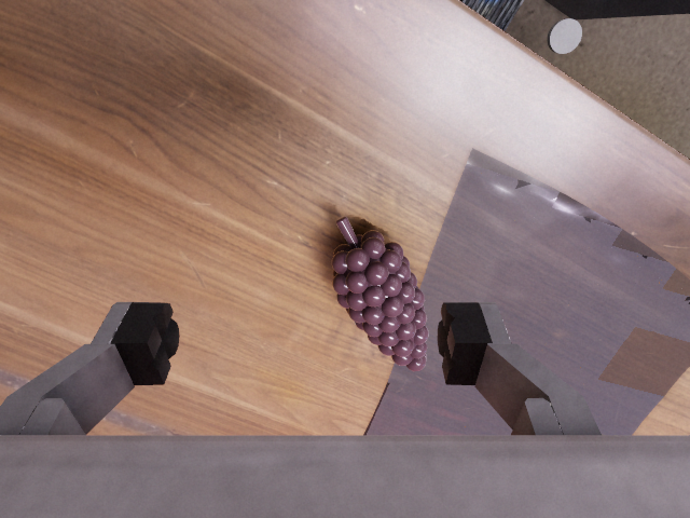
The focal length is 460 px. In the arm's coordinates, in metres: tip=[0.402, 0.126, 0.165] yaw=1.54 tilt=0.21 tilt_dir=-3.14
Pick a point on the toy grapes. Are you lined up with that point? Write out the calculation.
Toy grapes: at (387, 309)
Going straight down, the gripper lands at: (332, 145)
Gap right in the image ≈ 0.040 m
Gap up in the image ≈ -0.105 m
Image right, in the arm's axes = (cos(yaw), sin(yaw)) = (cos(1.54), sin(1.54)) = (0.031, 1.000)
Image up, in the arm's axes = (-sin(yaw), cos(yaw)) = (-1.000, 0.031)
Move = gap right · image right + gap up · image up = 0.040 · (0.031, 1.000) + (-0.105) · (-1.000, 0.031) = (0.106, 0.037) m
Target = tip + move = (0.402, 0.126) + (0.106, 0.037) = (0.508, 0.163) m
Length of the move = √(0.106² + 0.037²) = 0.112 m
Lined up (within 0.02 m)? 0.112 ≥ 0.02, so no
